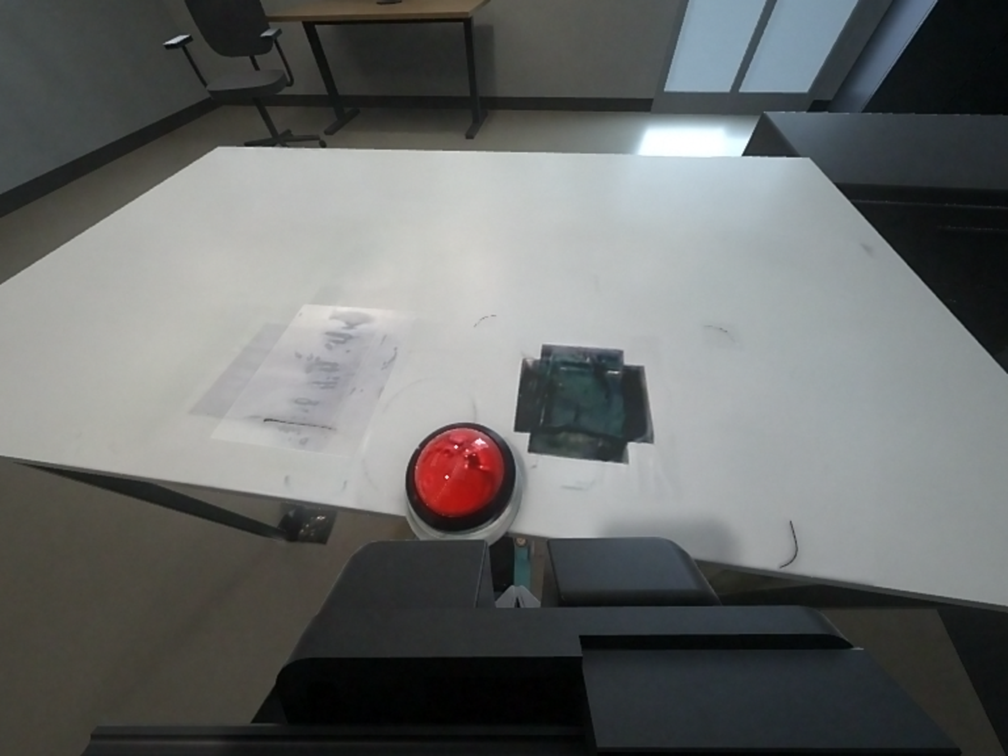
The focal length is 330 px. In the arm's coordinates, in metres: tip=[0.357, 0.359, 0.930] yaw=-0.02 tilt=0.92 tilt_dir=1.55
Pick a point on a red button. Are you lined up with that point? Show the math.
Red button: at (474, 498)
Spot straight below the gripper: (517, 609)
Gap right in the picture ≈ -0.033 m
Gap up in the picture ≈ 0.071 m
Picture right, in the arm's axes = (cos(yaw), sin(yaw)) = (cos(-0.02), sin(-0.02)) = (1.000, -0.020)
Picture up, in the arm's axes = (-sin(yaw), cos(yaw)) = (0.020, 1.000)
Move = gap right × picture right + gap up × picture up = -0.033 × (1.000, -0.020) + 0.071 × (0.020, 1.000) = (-0.032, 0.072) m
Target = tip + move = (0.357, 0.359) + (-0.032, 0.072) = (0.325, 0.431) m
Distance to move = √((-0.032)² + 0.072²) = 0.079 m
Lined up (within 0.02 m)? 0.079 ≥ 0.02, so no
